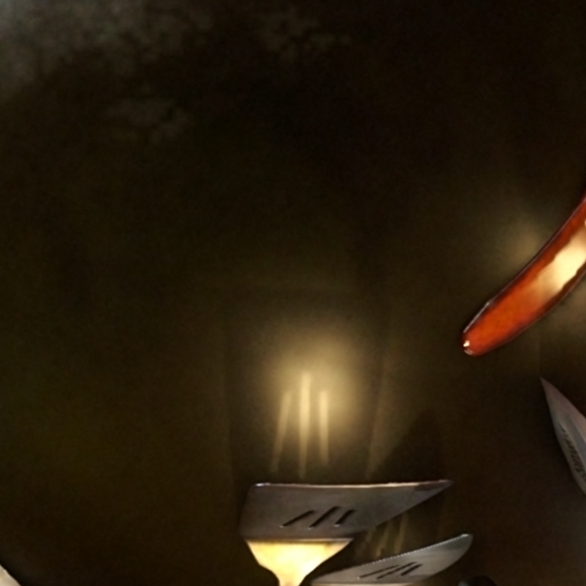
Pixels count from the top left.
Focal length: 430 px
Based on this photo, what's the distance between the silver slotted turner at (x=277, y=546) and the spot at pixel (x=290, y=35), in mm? 200 millimetres
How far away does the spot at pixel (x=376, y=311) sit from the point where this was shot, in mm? 142 millimetres
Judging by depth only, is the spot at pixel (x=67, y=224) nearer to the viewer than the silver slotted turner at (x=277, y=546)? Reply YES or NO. YES
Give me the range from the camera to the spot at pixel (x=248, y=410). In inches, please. 5.9 inches
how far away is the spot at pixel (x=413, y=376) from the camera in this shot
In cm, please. 15.2 centimetres
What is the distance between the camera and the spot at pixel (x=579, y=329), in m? 0.154 metres
